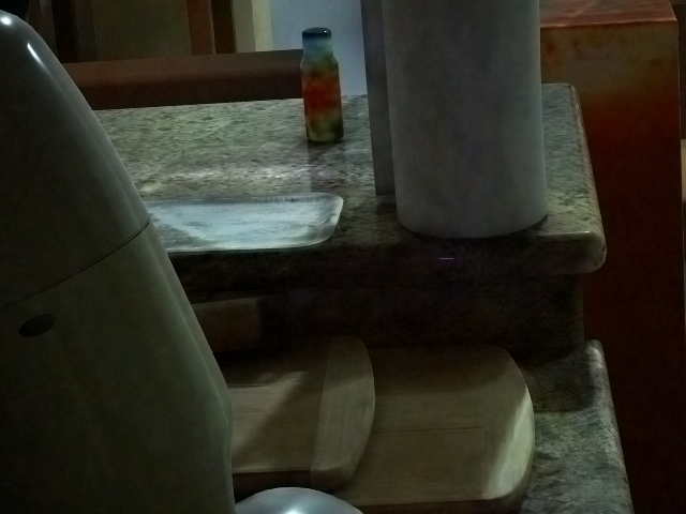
What's the z-distance of the point at (23, 242) from the camera in m? The depth is 0.85 m.
How far is the spice bottle at (323, 57) from me, looking through this camera in m? 2.29 m.
Which is nearer to us in this shot, the point at (118, 403) or the point at (651, 483)? That would be the point at (118, 403).
